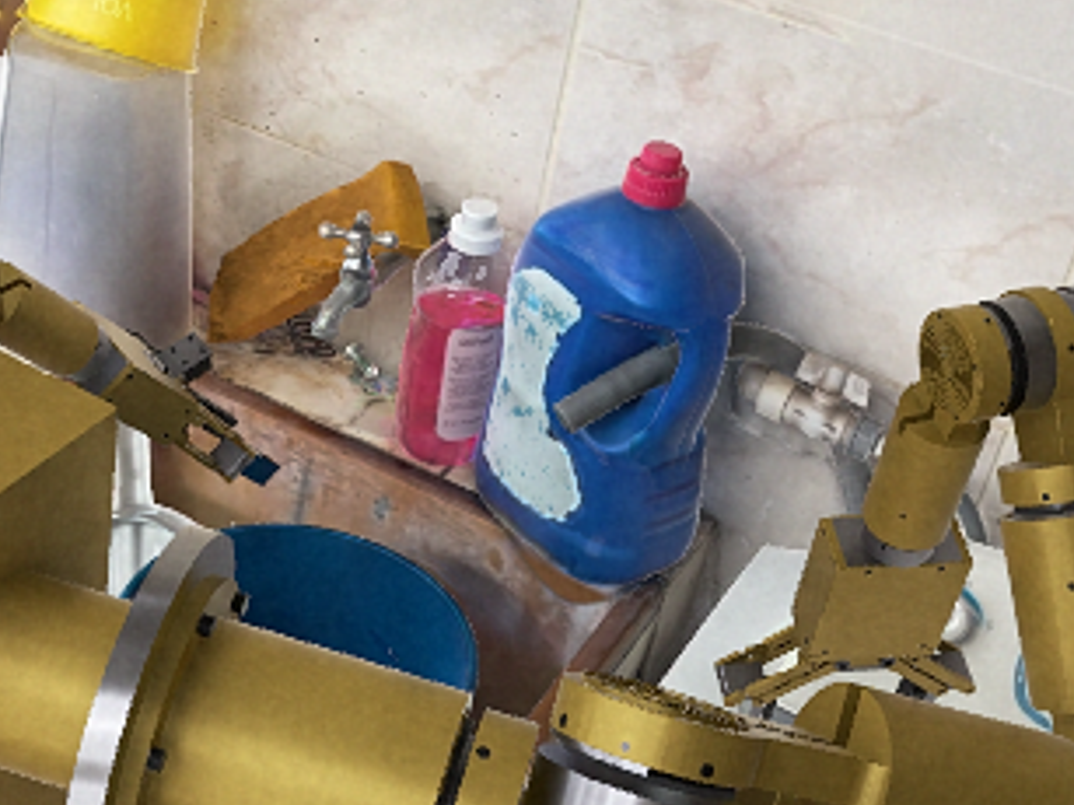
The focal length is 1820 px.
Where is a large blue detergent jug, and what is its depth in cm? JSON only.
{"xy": [627, 267], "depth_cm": 134.9}
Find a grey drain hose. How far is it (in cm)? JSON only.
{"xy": [648, 376], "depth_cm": 140.4}
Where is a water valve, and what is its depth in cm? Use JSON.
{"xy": [862, 428], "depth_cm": 140.4}
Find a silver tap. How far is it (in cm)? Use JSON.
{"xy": [327, 327], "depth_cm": 147.2}
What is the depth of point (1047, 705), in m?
0.964
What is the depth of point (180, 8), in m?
1.525
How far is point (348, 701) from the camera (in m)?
0.793
